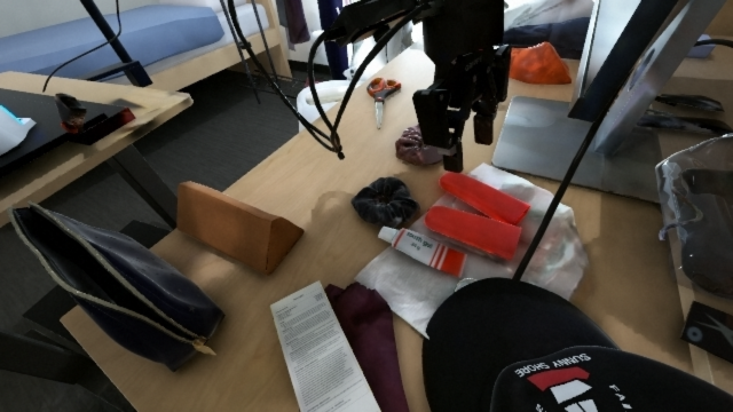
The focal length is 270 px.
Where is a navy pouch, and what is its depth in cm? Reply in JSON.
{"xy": [175, 311], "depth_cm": 21.5}
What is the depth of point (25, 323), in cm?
110.6
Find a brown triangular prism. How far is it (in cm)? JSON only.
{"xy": [227, 234], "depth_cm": 32.0}
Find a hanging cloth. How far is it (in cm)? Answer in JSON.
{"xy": [294, 26], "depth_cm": 170.4}
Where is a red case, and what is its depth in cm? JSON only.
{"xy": [517, 210], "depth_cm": 32.1}
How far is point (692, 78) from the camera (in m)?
0.524
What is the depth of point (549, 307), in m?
0.232
